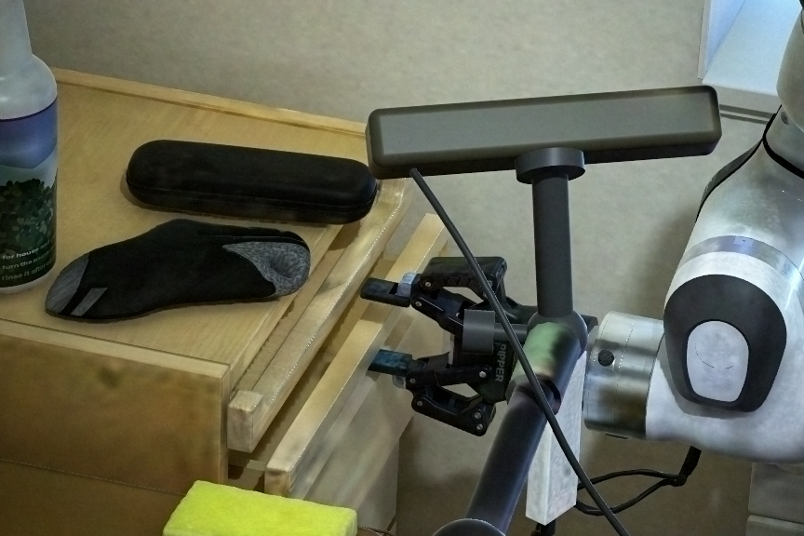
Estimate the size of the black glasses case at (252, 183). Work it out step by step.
Real size ~ 18.4 cm
Edges: (126, 170), (375, 196)
Size in the image = sqrt((375 - 126)**2 + (196 - 170)**2) = 250 px
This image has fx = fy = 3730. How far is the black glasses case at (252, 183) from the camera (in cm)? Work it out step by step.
Distance from the camera = focal length * real size / size in the image = 3730 * 18.4 / 250 = 274.5 cm
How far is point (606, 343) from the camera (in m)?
2.666
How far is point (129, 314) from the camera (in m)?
2.609
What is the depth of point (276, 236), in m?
2.668
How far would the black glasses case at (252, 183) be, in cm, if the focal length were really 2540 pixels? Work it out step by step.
Distance from the camera = focal length * real size / size in the image = 2540 * 18.4 / 250 = 186.9 cm
